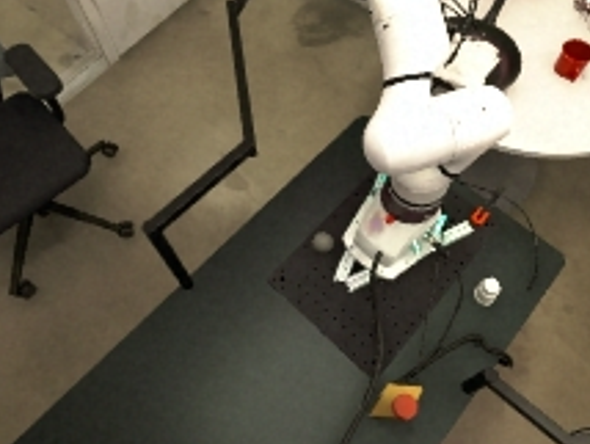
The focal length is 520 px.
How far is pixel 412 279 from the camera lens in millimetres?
1137

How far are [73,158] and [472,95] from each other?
1.332m

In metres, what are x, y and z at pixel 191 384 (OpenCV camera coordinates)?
(-0.203, 0.314, 1.077)

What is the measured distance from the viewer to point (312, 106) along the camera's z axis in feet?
7.695

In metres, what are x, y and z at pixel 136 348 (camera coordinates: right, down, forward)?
(-0.324, 0.251, 1.108)

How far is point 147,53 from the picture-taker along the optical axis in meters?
2.510

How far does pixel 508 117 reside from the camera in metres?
0.814

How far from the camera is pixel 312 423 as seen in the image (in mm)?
1042

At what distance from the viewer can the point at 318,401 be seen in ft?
3.470

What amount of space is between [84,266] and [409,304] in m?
1.419

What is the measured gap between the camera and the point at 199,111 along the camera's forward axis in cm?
235.2

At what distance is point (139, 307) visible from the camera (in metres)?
1.985

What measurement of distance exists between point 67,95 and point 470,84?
1.839 metres

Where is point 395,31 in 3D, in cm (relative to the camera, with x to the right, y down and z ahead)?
(15.8, -30.0, 77.5)

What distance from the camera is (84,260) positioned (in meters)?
2.069
